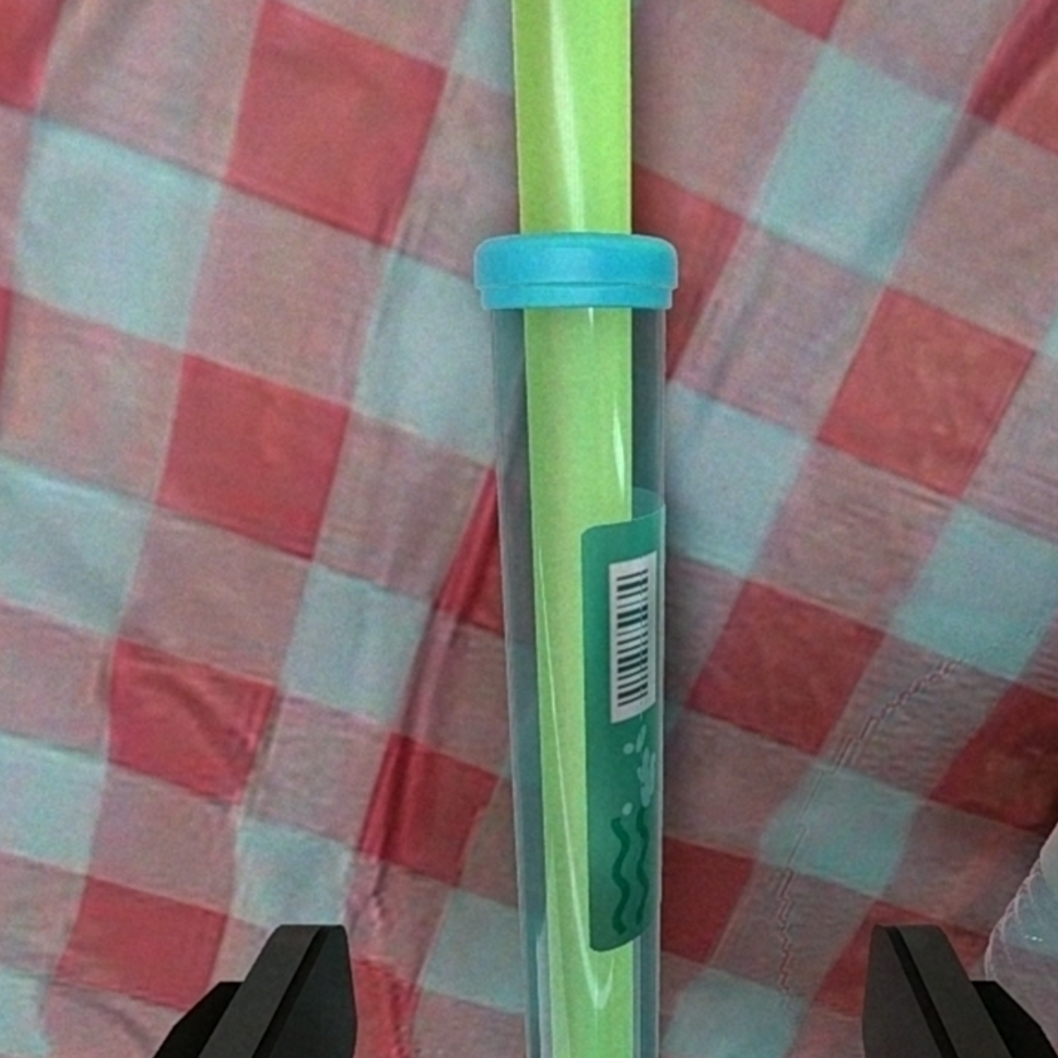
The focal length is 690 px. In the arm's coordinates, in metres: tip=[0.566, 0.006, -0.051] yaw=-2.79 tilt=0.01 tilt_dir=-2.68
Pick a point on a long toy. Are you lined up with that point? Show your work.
Long toy: pixel (590, 311)
Spot straight below the gripper: (611, 789)
Error right in the picture ≈ -0.003 m
Error up in the picture ≈ 0.080 m
Picture right, in the arm's axes = (cos(yaw), sin(yaw)) = (cos(-2.79), sin(-2.79)) = (-0.939, -0.344)
Picture up, in the arm's axes = (-sin(yaw), cos(yaw)) = (0.344, -0.939)
Move = error right × picture right + error up × picture up = -0.003 × (-0.939, -0.344) + 0.080 × (0.344, -0.939) = (0.030, -0.074) m
Target = tip + move = (0.566, 0.006) + (0.030, -0.074) = (0.596, -0.068) m
Length of the move = √(0.030² + (-0.074)²) = 0.080 m
Lined up (within 0.02 m)? 0.080 ≥ 0.02, so no
